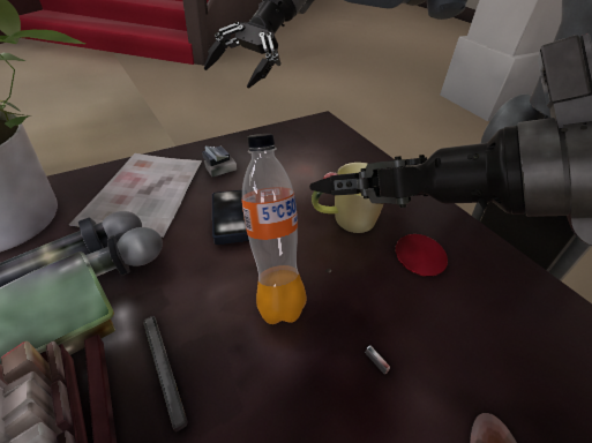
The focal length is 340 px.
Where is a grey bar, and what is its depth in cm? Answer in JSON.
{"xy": [171, 391], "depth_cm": 37.8}
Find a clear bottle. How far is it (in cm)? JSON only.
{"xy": [277, 260], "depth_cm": 41.4}
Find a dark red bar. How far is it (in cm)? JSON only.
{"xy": [97, 376], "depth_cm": 37.3}
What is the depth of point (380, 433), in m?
0.379
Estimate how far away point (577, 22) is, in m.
0.445
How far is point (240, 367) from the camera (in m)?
0.416
